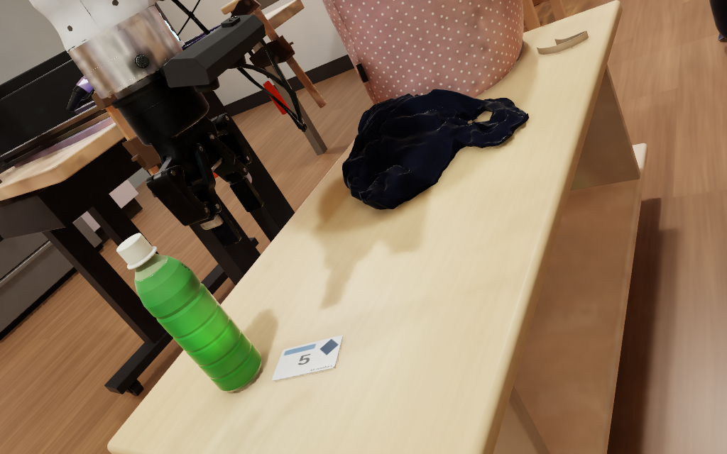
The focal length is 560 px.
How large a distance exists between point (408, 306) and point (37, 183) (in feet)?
2.116

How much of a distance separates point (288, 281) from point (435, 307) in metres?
0.283

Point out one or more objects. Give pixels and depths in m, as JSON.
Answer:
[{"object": "beige strap", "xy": [560, 42], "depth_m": 1.034}, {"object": "dark navy cloth", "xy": [417, 136], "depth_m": 0.913}, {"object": "green plastic bottle", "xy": [225, 354], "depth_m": 0.626}, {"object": "white card", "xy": [317, 360], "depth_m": 0.624}]

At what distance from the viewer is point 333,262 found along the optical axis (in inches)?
31.22

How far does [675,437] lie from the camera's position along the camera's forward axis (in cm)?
82.0

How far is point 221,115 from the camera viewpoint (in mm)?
598

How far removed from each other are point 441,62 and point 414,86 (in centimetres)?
6.9

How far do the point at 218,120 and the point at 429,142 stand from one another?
38.7cm

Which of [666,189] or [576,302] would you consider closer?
[576,302]

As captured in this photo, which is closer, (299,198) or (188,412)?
(188,412)

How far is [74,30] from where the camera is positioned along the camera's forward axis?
1.520ft

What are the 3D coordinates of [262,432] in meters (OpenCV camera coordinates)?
(-0.104, 0.212, 0.575)

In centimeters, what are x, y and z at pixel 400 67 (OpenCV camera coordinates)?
(7.0, -30.0, 104.6)

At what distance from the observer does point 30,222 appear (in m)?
1.359

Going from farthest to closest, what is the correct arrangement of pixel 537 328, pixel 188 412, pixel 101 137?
pixel 537 328 → pixel 101 137 → pixel 188 412

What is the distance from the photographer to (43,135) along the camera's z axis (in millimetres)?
1031

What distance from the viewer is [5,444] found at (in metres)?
1.848

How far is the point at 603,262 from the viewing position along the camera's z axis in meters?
0.996
